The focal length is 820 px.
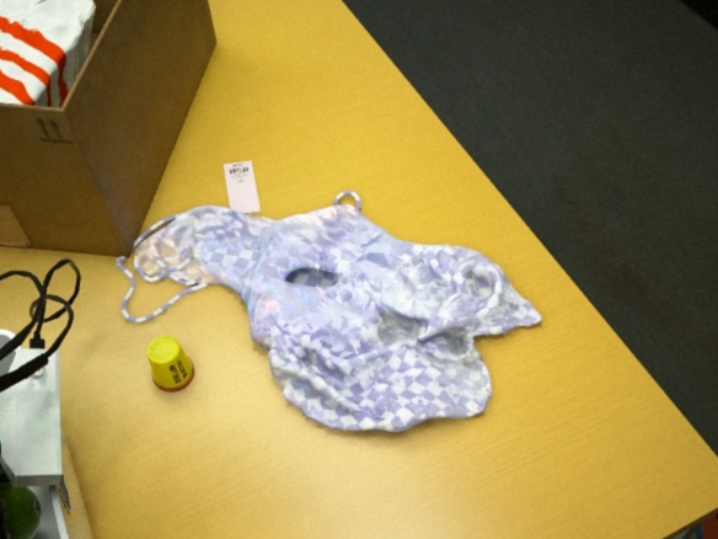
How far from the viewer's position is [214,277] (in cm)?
106.2

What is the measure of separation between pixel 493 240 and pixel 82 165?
0.524 m

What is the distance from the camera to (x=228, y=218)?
3.668 ft

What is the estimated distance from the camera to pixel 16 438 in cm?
69.6

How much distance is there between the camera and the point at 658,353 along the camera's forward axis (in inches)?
72.64

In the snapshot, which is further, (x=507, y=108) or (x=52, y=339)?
(x=507, y=108)

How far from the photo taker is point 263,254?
1062 millimetres

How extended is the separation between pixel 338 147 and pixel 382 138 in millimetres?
67

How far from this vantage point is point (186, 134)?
124.1 centimetres

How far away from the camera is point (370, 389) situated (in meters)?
0.940

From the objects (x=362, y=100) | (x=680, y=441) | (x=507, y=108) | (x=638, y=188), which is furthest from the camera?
(x=507, y=108)

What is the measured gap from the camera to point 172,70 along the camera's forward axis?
1185 millimetres

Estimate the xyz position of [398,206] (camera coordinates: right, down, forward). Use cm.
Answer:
(5.5, -8.7, 113.8)

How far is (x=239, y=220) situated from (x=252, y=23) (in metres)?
0.452

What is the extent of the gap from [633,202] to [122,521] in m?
1.628

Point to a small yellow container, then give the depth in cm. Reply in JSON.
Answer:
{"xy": [167, 368], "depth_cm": 93.8}

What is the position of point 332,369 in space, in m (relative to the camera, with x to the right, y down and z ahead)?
(-0.030, 0.115, 0.945)

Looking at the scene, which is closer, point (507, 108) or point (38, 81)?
point (38, 81)
